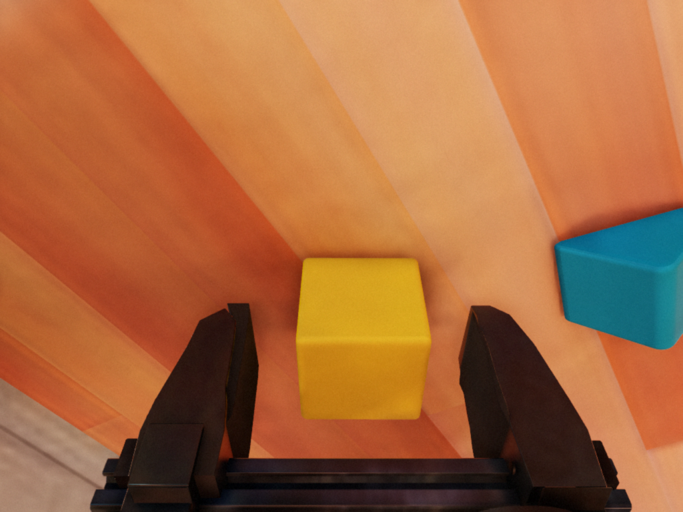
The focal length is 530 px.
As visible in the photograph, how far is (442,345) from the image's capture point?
159mm

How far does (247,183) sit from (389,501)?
74 mm

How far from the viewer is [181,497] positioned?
0.303ft

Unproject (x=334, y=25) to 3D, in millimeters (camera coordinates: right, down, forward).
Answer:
(-1, -44, 102)

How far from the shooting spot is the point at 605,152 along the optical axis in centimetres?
11.9

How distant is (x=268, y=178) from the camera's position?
4.86 inches

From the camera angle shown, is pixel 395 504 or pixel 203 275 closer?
pixel 395 504

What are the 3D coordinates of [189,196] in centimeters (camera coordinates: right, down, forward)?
(-3.6, -1.4, 12.7)

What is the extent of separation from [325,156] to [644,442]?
6.26 inches

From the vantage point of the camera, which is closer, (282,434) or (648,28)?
(648,28)

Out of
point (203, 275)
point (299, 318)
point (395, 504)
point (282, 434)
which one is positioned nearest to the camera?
point (395, 504)

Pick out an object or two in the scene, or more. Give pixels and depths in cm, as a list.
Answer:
- yellow block (343,373): 12.1 cm

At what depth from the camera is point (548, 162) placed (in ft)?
0.40

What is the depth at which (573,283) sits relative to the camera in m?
0.14

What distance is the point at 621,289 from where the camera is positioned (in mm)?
127

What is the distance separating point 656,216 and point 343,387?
0.280 ft

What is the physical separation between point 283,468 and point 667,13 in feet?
0.37

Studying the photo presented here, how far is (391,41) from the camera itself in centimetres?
10.4
